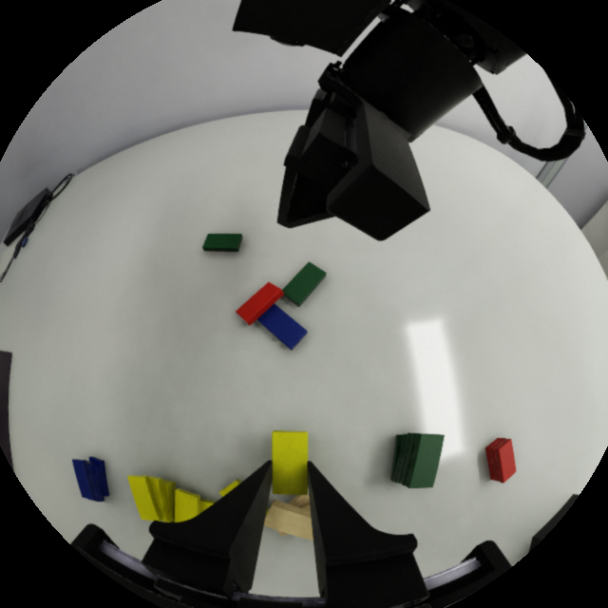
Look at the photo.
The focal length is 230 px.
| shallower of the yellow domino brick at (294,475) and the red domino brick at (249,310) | yellow domino brick |
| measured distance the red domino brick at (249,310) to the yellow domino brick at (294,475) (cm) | 13.5 |
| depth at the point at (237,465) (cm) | 15.1 |
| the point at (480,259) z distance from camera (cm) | 24.1 |
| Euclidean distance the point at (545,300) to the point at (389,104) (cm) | 38.3 |
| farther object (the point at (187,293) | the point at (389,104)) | point at (187,293) |
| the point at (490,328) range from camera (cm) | 20.2 |
